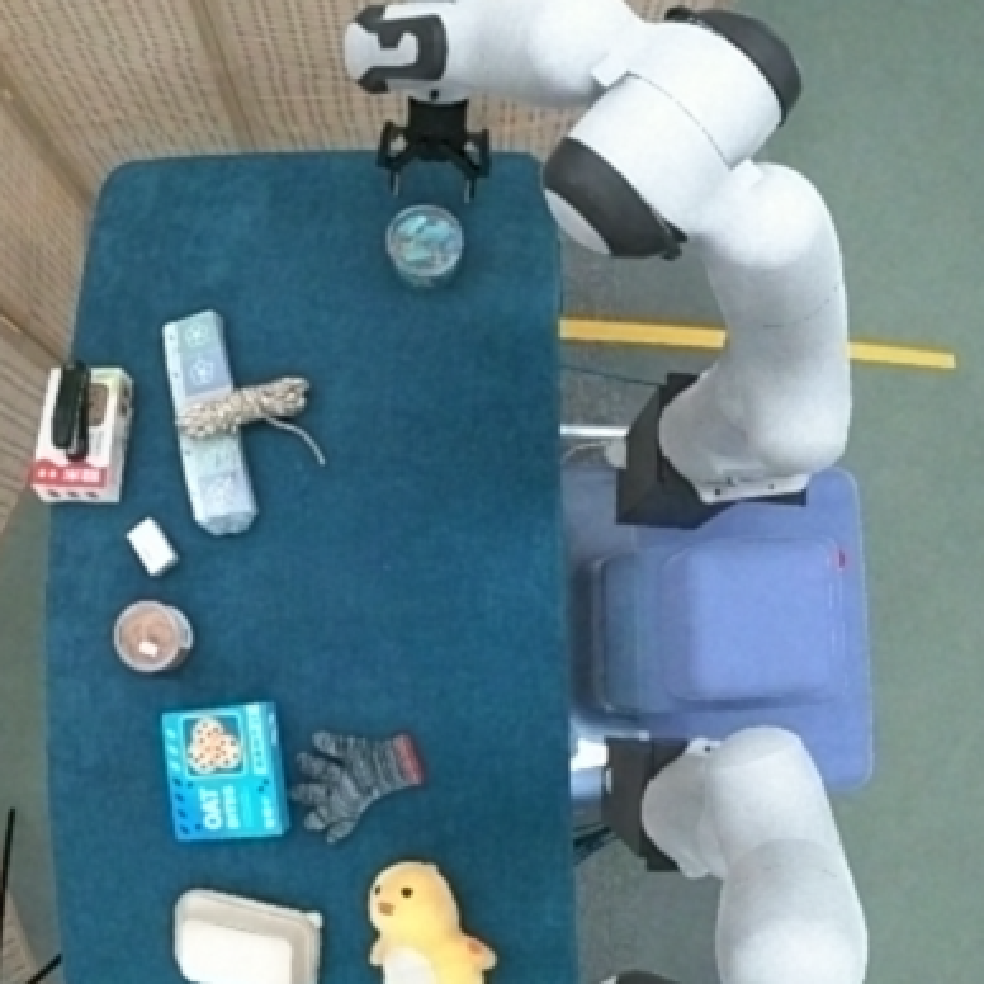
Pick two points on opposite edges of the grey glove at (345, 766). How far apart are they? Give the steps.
Real size ≈ 10.8 cm
Opposite edges: (320, 730), (370, 801)
Apparent size = √((370 − 320)² + (801 − 730)²) = 87 px
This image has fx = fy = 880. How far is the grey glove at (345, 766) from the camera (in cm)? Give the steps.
Depth = focal length × real size / apparent size = 880 × 10.8 / 87 = 109.2 cm
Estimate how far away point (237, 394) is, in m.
1.07
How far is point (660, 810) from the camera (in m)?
1.04
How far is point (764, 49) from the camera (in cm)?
55.9
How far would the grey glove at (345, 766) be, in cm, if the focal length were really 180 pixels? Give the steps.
Depth = focal length × real size / apparent size = 180 × 10.8 / 87 = 22.3 cm
